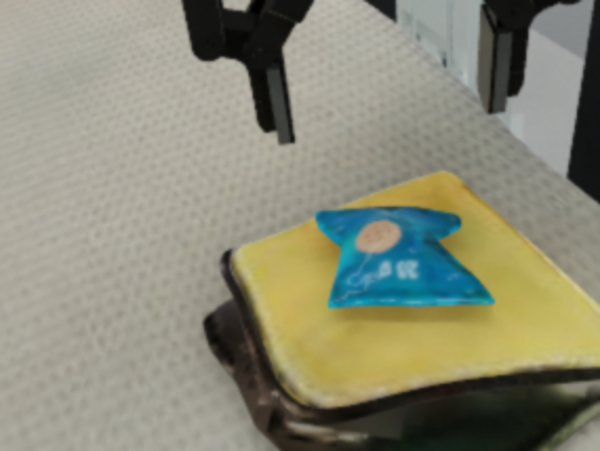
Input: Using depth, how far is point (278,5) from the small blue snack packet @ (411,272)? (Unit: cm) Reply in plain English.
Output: The direct distance between point (278,5) and the small blue snack packet @ (411,272) works out to 13.9 centimetres.
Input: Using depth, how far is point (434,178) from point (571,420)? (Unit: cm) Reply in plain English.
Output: The direct distance between point (434,178) and point (571,420) works out to 15.9 centimetres.
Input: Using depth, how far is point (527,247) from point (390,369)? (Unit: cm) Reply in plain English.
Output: The direct distance between point (527,247) and point (390,369) works out to 10.8 centimetres.
